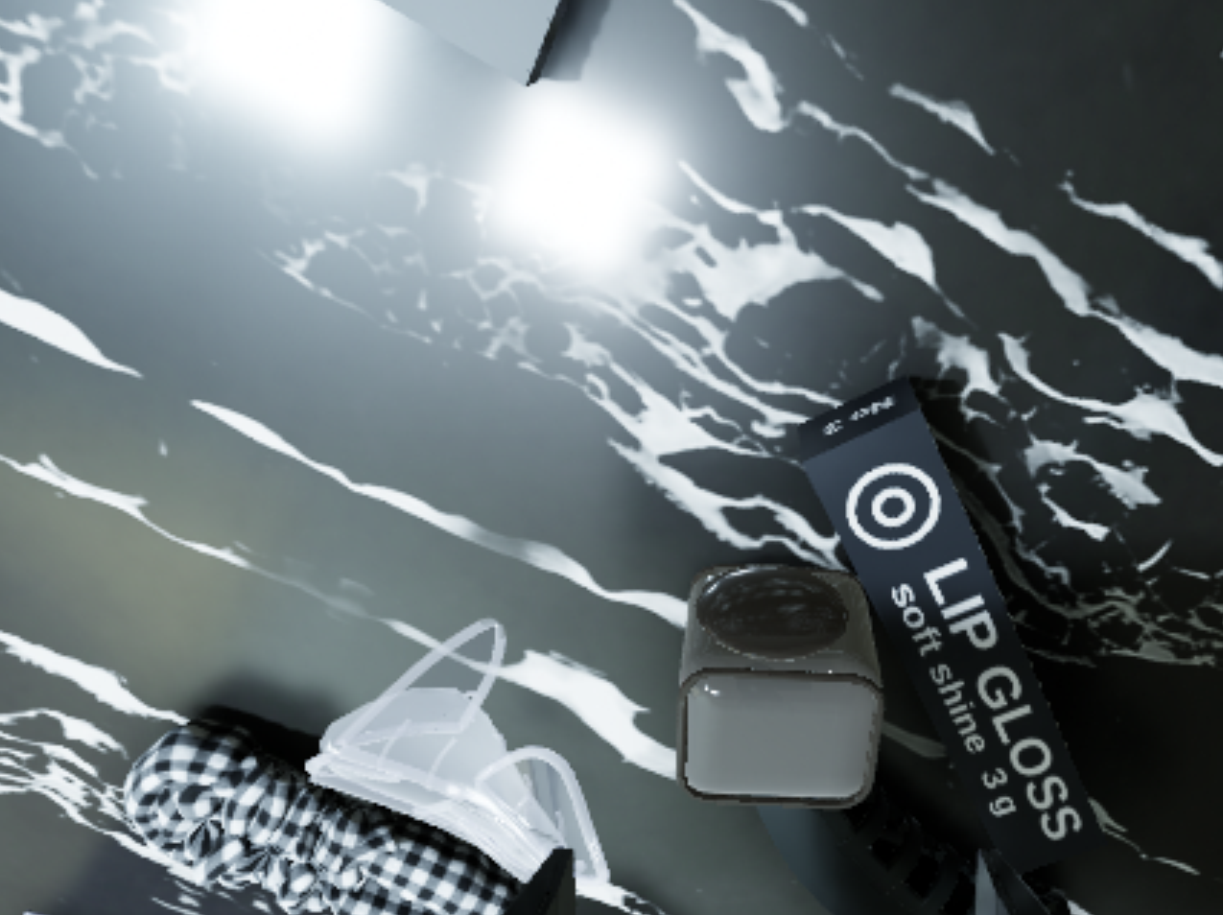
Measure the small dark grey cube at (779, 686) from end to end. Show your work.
Actual size ~ 5.0 cm
Edges: (779, 564), (779, 805)
Size in pixels = 805 - 564 = 241 px
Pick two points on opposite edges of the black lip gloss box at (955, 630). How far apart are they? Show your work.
Actual size ~ 2.4 cm
Edges: (899, 655), (1006, 609)
Size in pixels = sqrt((1006 - 899)**2 + (655 - 609)**2) = 116 px
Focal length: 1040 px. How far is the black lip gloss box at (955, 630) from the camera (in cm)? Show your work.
Depth = focal length * actual size / size in pixels = 1040 * 2.4 / 116 = 21.5 cm
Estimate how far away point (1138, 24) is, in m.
0.18
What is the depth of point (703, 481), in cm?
21.8
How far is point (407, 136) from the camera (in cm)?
18.5
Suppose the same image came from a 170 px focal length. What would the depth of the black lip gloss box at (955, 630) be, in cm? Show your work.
Depth = focal length * actual size / size in pixels = 170 * 2.4 / 116 = 3.5 cm
